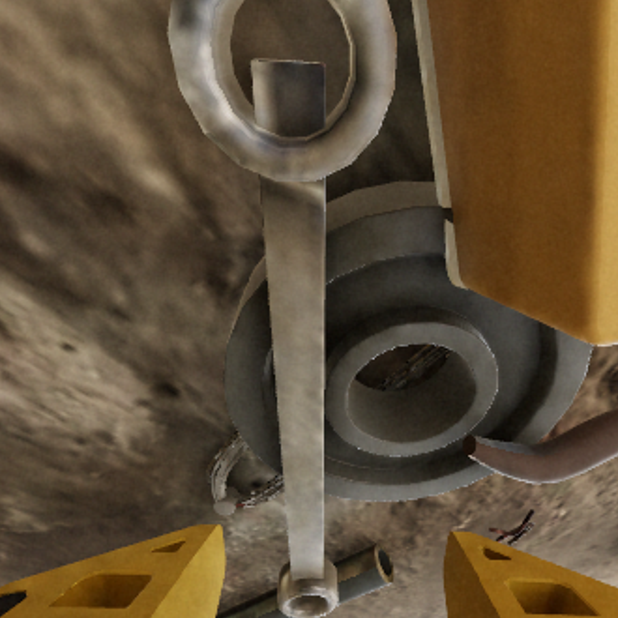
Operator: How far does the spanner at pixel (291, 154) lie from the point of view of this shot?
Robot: 87 mm
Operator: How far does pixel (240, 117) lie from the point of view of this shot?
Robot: 87 mm
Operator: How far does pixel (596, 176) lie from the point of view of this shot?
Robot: 57 mm
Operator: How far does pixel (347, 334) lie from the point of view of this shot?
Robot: 129 mm
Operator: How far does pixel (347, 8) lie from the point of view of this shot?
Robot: 78 mm
